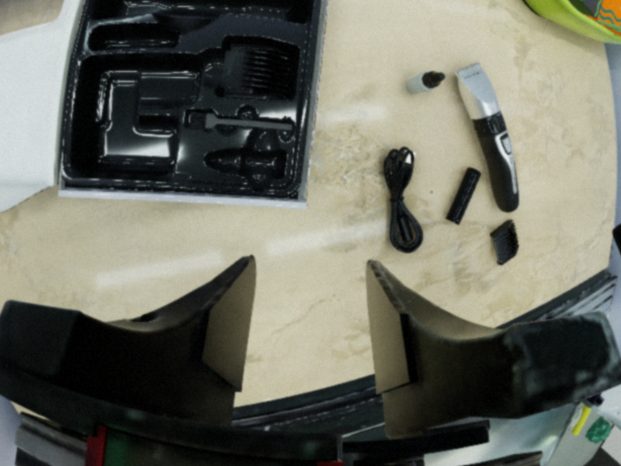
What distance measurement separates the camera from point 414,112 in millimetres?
310

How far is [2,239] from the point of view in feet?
0.807

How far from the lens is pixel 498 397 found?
0.036 m

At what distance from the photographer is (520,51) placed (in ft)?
1.041

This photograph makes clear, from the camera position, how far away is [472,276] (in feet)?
1.231

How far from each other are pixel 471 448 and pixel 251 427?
450 millimetres

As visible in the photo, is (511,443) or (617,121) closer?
(617,121)

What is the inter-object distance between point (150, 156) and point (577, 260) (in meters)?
0.648

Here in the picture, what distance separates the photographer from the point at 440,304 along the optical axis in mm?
374

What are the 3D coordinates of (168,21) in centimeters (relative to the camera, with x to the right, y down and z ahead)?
(-11.8, -17.7, 20.9)

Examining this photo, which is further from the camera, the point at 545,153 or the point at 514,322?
the point at 514,322

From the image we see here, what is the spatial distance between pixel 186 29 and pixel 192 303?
0.238 m

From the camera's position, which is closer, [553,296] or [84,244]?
[84,244]

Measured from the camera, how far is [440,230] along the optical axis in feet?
1.143

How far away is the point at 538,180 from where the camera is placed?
0.367m

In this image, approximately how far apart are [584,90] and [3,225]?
835mm

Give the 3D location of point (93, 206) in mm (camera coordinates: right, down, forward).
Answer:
(-214, -26, 266)
